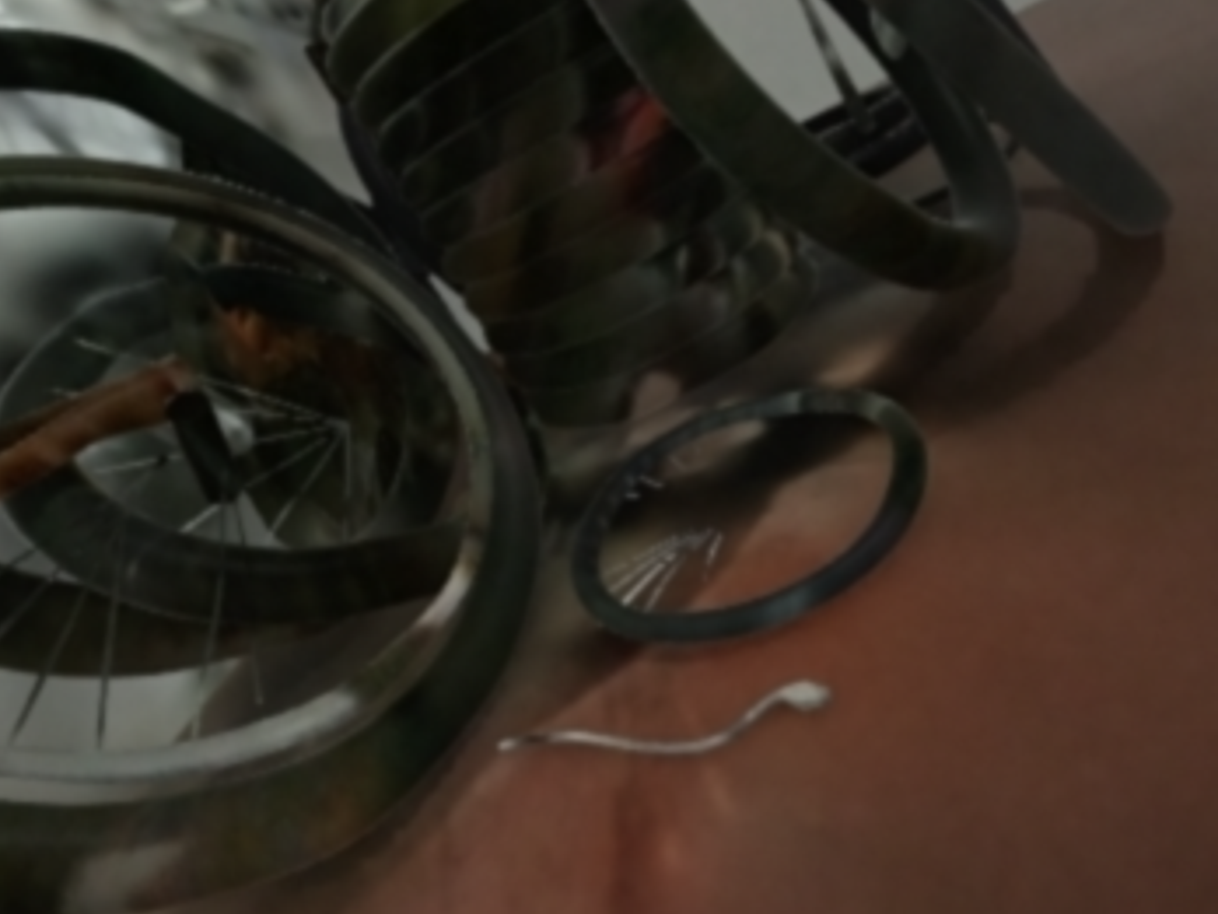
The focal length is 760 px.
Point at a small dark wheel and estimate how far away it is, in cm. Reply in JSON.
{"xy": [740, 614], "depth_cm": 48.5}
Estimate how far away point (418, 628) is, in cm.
55.0
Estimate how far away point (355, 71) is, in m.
0.883
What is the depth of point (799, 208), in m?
0.589
